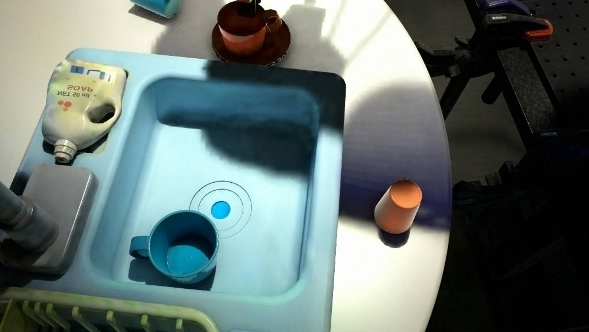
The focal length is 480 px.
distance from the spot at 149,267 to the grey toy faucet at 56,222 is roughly 95mm
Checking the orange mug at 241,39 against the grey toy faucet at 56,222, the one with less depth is the grey toy faucet.
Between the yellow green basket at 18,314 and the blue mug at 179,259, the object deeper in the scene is the blue mug.
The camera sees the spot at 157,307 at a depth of 340mm.
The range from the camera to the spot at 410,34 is 2042mm.
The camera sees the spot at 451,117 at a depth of 1844mm.
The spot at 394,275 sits 470mm from the camera.
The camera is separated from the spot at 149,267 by 424mm.
